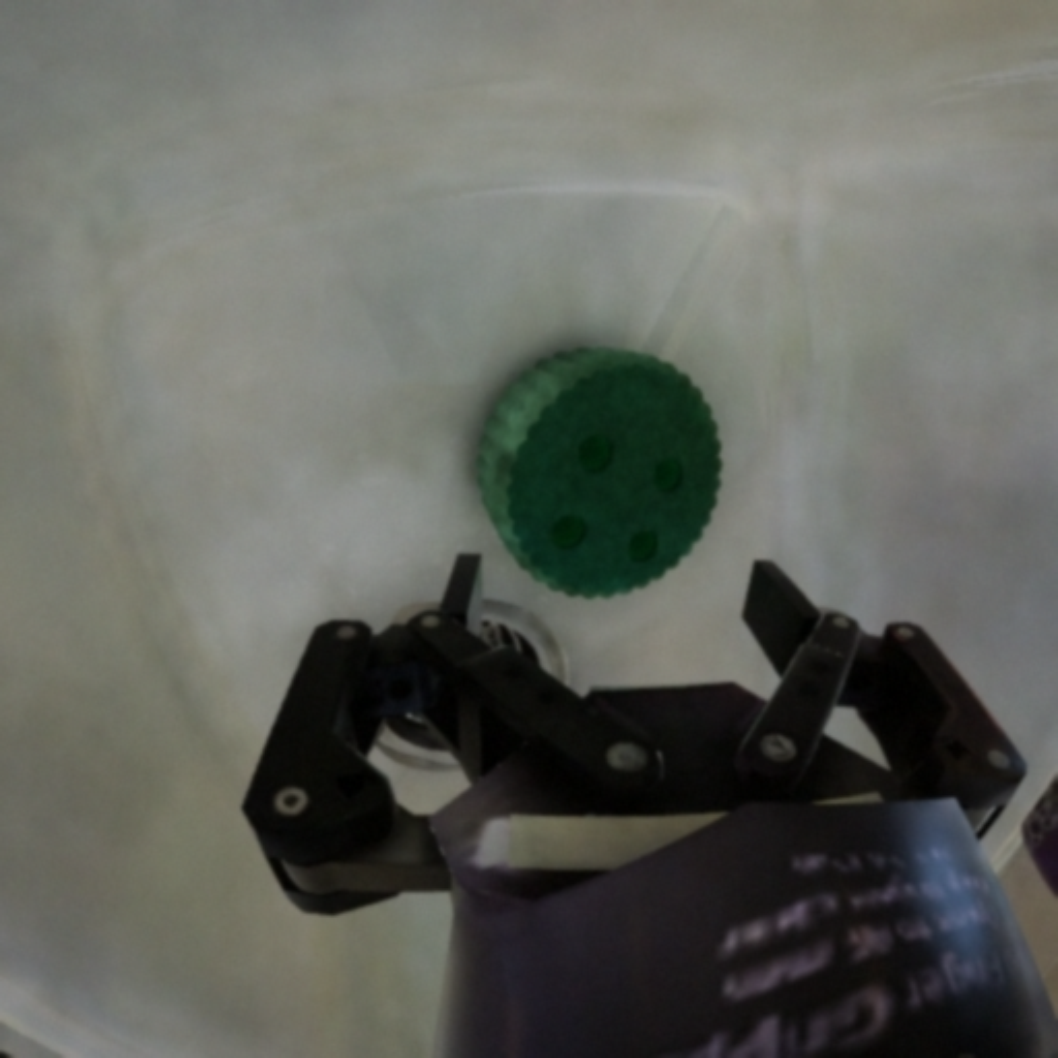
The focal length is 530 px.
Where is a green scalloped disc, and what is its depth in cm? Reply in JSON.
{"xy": [583, 505], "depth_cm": 19.3}
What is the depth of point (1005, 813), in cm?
15.9
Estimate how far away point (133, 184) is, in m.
0.114
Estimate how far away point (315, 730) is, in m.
0.080
